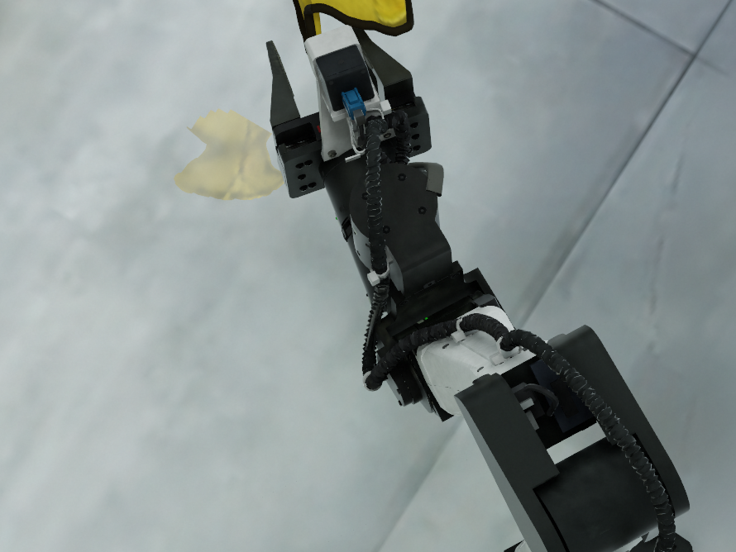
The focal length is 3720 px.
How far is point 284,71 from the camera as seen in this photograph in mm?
2492

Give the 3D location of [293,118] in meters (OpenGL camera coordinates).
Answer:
(-0.049, 0.104, -2.463)

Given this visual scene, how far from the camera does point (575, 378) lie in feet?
7.065

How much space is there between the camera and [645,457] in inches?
84.13

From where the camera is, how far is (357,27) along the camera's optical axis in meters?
2.480

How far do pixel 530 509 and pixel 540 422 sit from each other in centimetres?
7.2

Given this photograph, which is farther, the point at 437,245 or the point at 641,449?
the point at 437,245

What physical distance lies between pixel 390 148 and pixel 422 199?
10.7 cm

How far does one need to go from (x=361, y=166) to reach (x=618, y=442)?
1.277ft

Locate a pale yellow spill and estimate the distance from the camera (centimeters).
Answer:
(230, 161), 269.6 centimeters

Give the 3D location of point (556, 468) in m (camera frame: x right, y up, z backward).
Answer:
(0.111, -0.113, -2.181)

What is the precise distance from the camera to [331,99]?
239.5 cm

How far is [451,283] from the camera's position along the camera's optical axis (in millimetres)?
2415

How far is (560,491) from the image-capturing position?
7.154 feet

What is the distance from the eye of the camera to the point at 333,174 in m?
2.463

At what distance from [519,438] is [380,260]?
8.05 inches

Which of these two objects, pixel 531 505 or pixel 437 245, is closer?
pixel 531 505

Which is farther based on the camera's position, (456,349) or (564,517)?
(456,349)
